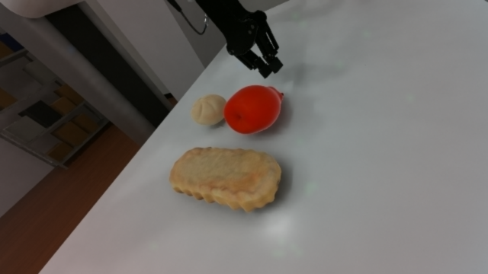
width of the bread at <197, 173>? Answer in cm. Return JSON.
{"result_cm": 6.2}

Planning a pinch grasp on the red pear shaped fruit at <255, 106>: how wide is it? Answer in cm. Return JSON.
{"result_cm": 7.2}

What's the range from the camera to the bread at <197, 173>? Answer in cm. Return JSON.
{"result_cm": 21.6}

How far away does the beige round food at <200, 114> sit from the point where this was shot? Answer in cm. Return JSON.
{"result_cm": 30.6}

